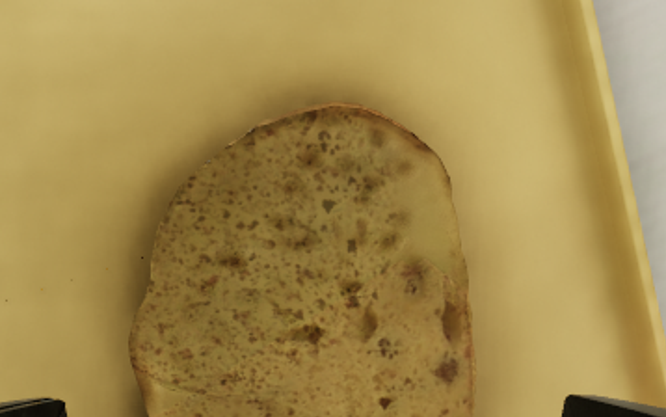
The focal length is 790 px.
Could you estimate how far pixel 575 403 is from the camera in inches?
5.37

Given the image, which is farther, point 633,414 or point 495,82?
point 495,82

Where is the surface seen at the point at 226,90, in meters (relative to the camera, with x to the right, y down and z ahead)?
(-0.025, -0.027, 0.186)

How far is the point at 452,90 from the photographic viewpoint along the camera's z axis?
0.611ft

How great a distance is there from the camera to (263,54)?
184mm

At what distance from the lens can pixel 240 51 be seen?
184 millimetres

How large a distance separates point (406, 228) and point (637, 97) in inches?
2.66

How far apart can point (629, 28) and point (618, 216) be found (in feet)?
0.144

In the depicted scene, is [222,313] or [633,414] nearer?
[633,414]

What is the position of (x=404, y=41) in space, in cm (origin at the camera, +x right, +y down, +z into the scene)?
(1.6, -3.8, 18.3)

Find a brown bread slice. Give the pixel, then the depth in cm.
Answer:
[354, 259], 17.4 cm

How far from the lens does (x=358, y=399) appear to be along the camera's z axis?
0.596 feet

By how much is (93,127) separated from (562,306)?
0.123m

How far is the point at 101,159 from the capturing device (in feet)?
0.621

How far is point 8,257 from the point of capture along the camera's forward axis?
0.195 meters

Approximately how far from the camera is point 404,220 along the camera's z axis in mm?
172

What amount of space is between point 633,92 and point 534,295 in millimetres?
54

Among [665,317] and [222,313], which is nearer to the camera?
[222,313]
